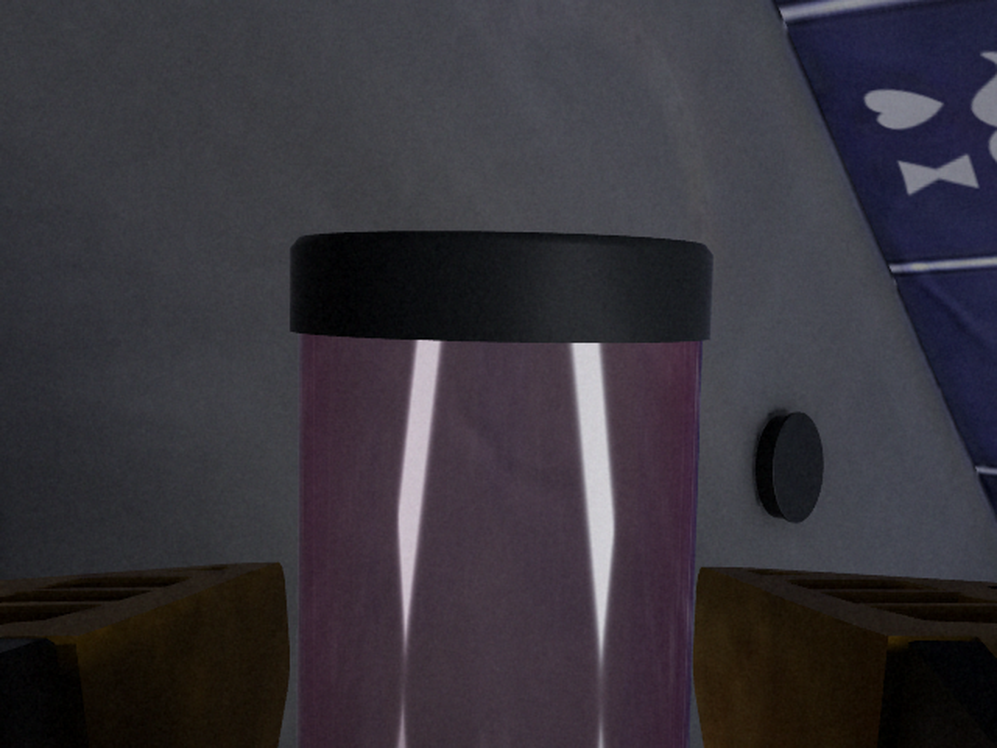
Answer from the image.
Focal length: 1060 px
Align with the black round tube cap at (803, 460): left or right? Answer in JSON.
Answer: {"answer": "right"}
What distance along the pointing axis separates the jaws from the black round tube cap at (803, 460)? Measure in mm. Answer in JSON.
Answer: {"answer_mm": 272}
